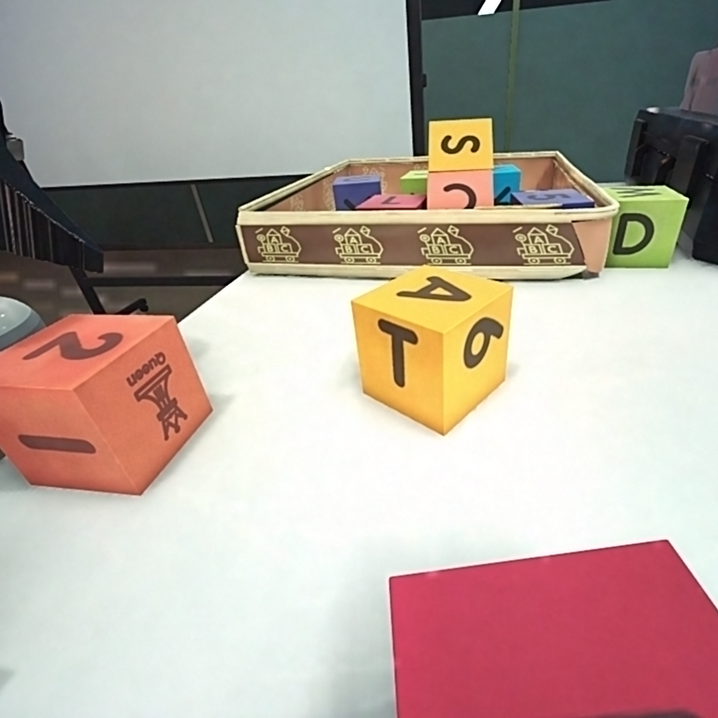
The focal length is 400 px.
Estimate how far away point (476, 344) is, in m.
0.160
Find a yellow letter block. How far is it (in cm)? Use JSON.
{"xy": [422, 351], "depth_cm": 15.1}
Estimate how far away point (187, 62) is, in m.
1.284
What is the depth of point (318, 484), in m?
0.148
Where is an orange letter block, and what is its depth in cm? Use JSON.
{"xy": [44, 413], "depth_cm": 13.1}
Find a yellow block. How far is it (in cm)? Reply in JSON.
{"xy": [465, 154], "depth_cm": 31.1}
